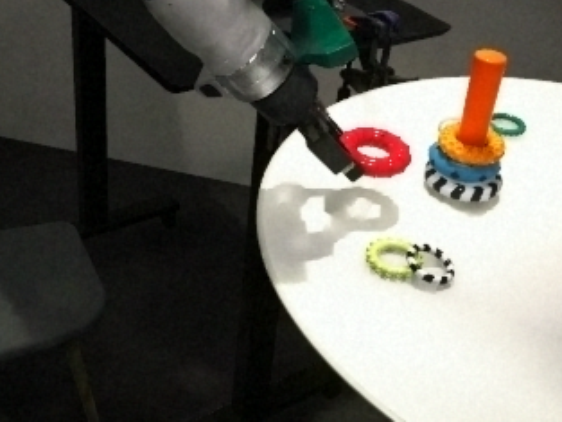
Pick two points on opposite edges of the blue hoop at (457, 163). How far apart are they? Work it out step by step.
Real size ~ 9.0 cm
Edges: (427, 154), (494, 175)
Size in the image = sqrt((494 - 427)**2 + (175 - 154)**2) = 70 px
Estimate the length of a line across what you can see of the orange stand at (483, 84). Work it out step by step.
Real size ~ 12.5 cm
Edges: (468, 145), (492, 50)
Size in the image = sqrt((492 - 468)**2 + (145 - 50)**2) = 98 px
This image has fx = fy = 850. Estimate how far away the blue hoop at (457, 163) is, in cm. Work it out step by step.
Distance = focal length * real size / size in the image = 850 * 9.0 / 70 = 109.3 cm
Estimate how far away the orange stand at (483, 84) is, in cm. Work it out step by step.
Distance = focal length * real size / size in the image = 850 * 12.5 / 98 = 108.4 cm
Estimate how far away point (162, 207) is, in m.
2.703
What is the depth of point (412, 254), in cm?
96.4
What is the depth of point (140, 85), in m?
2.920
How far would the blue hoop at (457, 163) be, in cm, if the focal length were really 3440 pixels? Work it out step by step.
Distance = focal length * real size / size in the image = 3440 * 9.0 / 70 = 442.3 cm
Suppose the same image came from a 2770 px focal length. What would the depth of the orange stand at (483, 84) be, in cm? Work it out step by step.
Distance = focal length * real size / size in the image = 2770 * 12.5 / 98 = 353.3 cm
